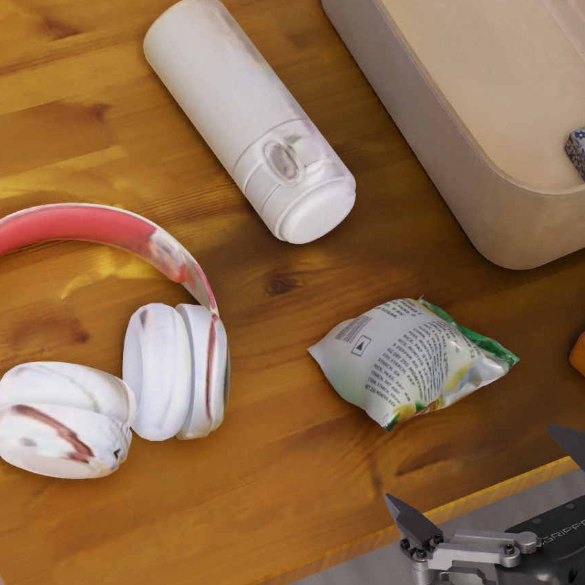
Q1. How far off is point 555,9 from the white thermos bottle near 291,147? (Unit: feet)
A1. Close to 0.9ft.

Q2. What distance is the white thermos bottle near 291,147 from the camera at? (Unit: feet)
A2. Close to 4.1ft.

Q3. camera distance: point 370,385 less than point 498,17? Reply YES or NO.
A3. YES.

